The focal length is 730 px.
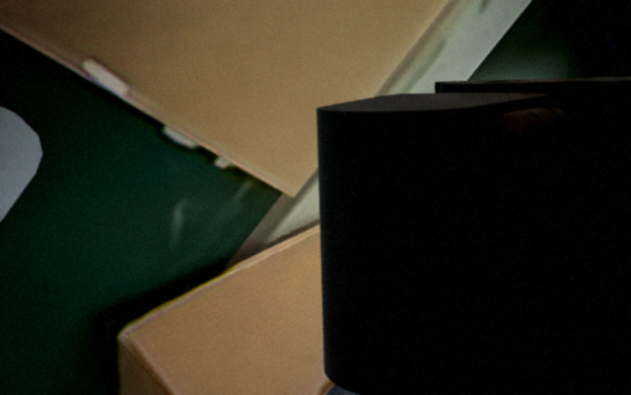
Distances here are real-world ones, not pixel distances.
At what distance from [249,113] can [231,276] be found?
0.208ft

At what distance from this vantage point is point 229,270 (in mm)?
268

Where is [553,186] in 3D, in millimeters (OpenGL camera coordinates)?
(18, 1, -56)

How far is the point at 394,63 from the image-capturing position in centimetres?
27.0

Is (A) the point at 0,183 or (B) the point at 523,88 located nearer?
(B) the point at 523,88

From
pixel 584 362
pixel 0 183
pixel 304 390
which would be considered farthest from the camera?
pixel 304 390

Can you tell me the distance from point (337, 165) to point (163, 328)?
21.0 cm

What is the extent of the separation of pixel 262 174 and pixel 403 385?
0.214 metres

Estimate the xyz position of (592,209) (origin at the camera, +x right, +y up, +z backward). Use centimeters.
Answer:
(2.6, -0.1, -6.8)

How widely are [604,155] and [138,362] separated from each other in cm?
19.7

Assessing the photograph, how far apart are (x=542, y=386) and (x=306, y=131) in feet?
0.676

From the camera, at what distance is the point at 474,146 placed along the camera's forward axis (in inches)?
1.92

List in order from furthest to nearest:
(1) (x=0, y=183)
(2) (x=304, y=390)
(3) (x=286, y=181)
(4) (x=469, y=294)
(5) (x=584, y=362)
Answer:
(3) (x=286, y=181) > (2) (x=304, y=390) > (1) (x=0, y=183) > (5) (x=584, y=362) > (4) (x=469, y=294)

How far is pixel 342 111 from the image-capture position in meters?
0.047

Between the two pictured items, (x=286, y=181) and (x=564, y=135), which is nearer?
(x=564, y=135)

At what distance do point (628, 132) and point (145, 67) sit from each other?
162mm

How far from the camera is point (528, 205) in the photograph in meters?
0.051

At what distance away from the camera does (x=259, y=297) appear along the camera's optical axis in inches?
10.25

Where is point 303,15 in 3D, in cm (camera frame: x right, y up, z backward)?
(-0.4, 5.7, -22.9)

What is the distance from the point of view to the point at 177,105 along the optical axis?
219mm

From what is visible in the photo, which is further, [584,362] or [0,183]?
[0,183]

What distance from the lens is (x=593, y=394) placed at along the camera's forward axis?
73mm

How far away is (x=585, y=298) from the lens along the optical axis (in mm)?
70
